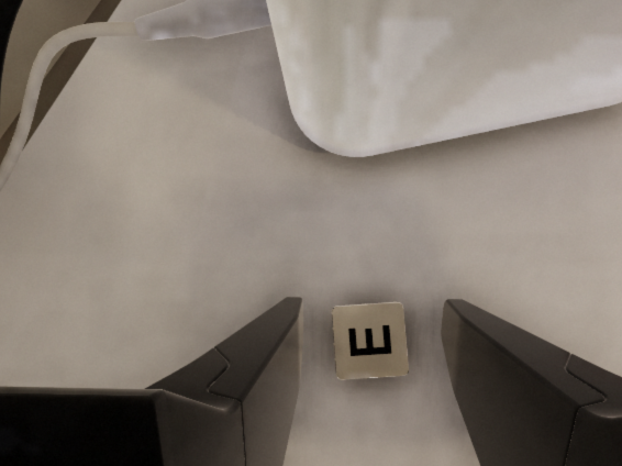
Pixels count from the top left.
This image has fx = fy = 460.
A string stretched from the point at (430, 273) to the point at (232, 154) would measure 66mm.
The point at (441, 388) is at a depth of 123mm.
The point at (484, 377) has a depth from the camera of 84mm.
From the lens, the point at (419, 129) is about 108mm away.
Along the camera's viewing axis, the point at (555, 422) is 62mm out.
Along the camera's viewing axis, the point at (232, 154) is 135mm out.
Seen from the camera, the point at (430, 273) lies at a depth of 128mm.
